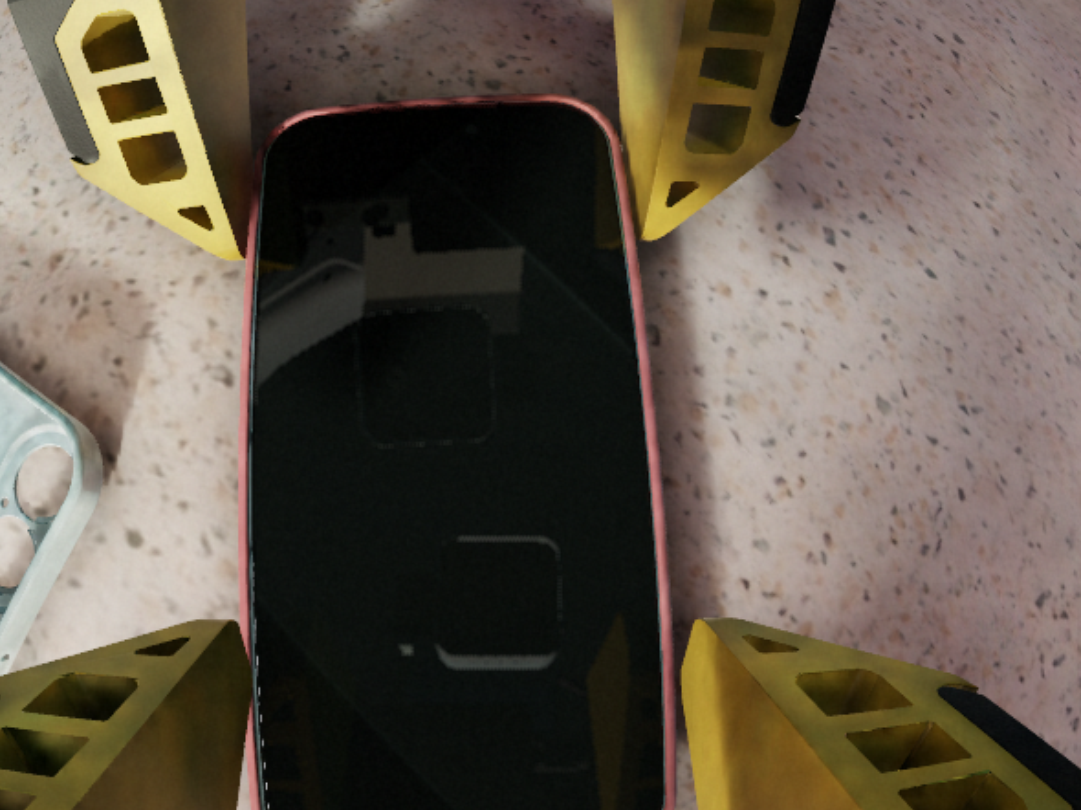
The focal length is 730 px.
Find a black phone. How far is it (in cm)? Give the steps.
Position in the image: (488, 662)
Edges: (249, 496), (650, 478)
Apparent span = sqrt((650 - 249)^2 + (496 - 478)^2) = 401 px
Real span ≈ 7.0 cm
Depth = focal length * real span / apparent span = 730 * 7.0 / 401 = 12.7 cm
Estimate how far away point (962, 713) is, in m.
0.060
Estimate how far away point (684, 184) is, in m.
0.127
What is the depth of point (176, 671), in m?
0.076
